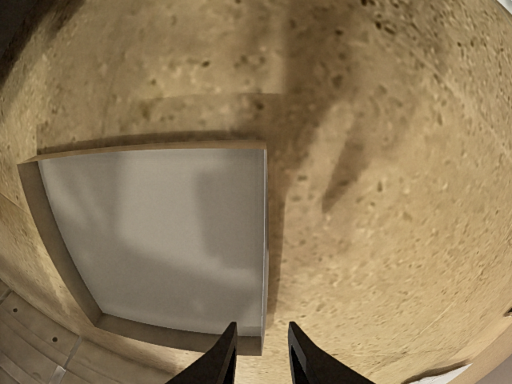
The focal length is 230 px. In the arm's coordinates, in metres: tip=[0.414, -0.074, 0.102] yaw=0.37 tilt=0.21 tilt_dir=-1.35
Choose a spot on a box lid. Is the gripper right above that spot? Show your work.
Box lid: pixel (154, 238)
Going straight down, the gripper lands at: (263, 271)
Offset right in the image ~ -0.083 m
Offset up in the image ~ 0.027 m
Image right, in the arm's axes = (cos(yaw), sin(yaw)) = (cos(0.37), sin(0.37)) = (0.932, 0.362)
Image up, in the arm's axes = (-sin(yaw), cos(yaw)) = (-0.362, 0.932)
Move = offset right * image right + offset up * image up = -0.083 * (0.932, 0.362) + 0.027 * (-0.362, 0.932) = (-0.087, -0.005) m
Target = tip + move = (0.414, -0.074) + (-0.087, -0.005) = (0.327, -0.079) m
Length of the move = sqrt((-0.087)**2 + (-0.005)**2) = 0.087 m
Lined up (within 0.02 m)? 0.087 >= 0.02, so no
